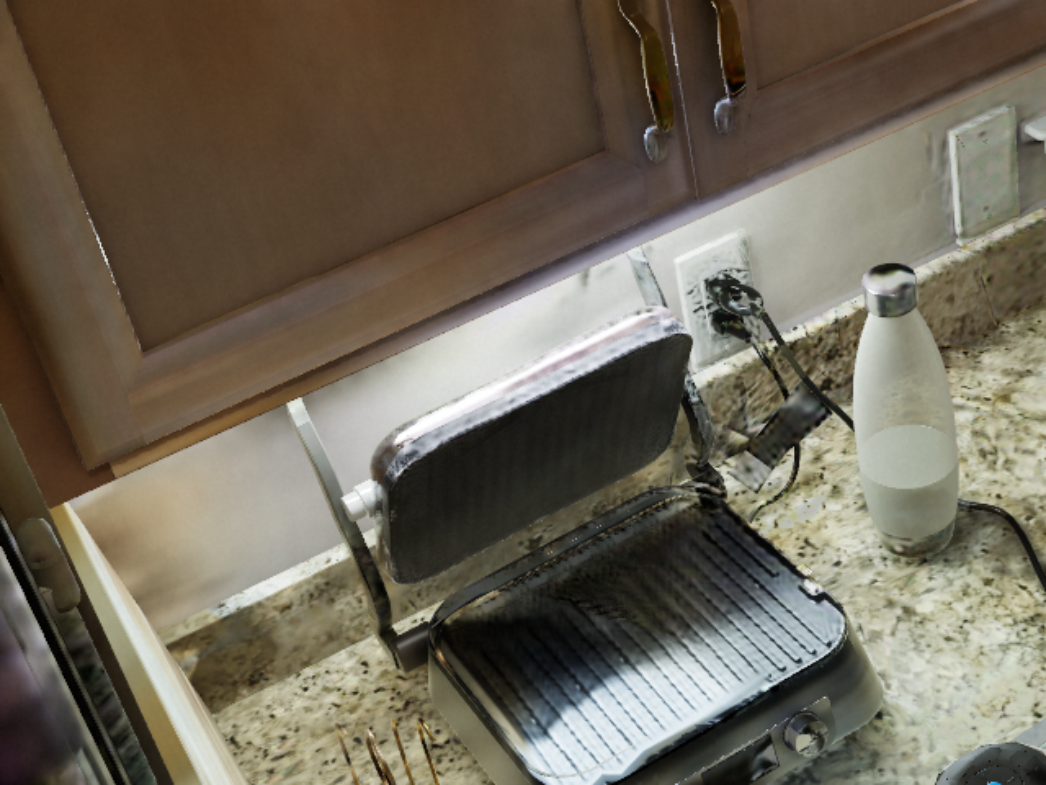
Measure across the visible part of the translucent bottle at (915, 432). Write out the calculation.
Real size ≈ 8.3 cm
Opposite edges: (856, 439), (956, 428)
Size in the image = √((956 - 856)² + (439 - 428)²) = 101 px
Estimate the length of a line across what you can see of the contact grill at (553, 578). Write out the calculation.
Real size ≈ 33.0 cm
Opposite edges: (395, 667), (723, 484)
Size in the image = √((723 - 395)² + (667 - 484)²) = 376 px
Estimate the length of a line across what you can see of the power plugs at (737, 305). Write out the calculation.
Real size ≈ 5.7 cm
Opposite edges: (734, 276), (741, 340)
Size in the image = √((741 - 734)² + (340 - 276)²) = 64 px
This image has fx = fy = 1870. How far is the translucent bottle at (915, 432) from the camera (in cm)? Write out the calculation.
Distance = focal length × real size / size in the image = 1870 × 8.3 / 101 = 153.7 cm
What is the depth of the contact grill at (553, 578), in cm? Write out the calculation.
Distance = focal length × real size / size in the image = 1870 × 33.0 / 376 = 164.1 cm
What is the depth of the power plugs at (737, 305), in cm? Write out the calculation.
Distance = focal length × real size / size in the image = 1870 × 5.7 / 64 = 166.5 cm
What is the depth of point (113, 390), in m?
1.096
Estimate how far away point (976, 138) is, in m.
1.758
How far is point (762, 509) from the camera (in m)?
1.723
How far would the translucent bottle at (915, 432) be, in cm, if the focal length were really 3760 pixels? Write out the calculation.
Distance = focal length × real size / size in the image = 3760 × 8.3 / 101 = 309.0 cm
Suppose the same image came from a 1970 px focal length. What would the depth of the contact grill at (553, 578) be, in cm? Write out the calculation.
Distance = focal length × real size / size in the image = 1970 × 33.0 / 376 = 172.9 cm
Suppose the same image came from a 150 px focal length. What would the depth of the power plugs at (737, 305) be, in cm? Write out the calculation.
Distance = focal length × real size / size in the image = 150 × 5.7 / 64 = 13.4 cm
